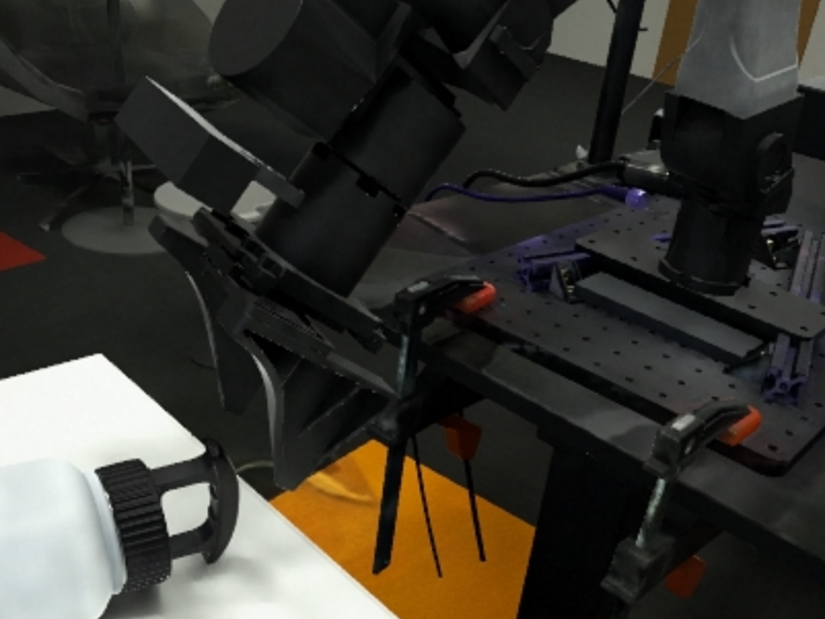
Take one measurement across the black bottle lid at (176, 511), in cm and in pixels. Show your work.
Actual size ≈ 7.0 cm
Edge pixels: (119, 528), (240, 494)
Size in the image = √((240 - 119)² + (528 - 494)²) = 126 px
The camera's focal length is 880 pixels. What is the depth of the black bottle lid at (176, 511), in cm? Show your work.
Depth = focal length · actual size / size in the image = 880 · 7.0 / 126 = 48.9 cm
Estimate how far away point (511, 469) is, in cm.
189.4
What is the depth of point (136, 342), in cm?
214.7
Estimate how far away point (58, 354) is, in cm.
205.4
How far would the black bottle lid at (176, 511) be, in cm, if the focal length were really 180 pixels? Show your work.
Depth = focal length · actual size / size in the image = 180 · 7.0 / 126 = 10.0 cm
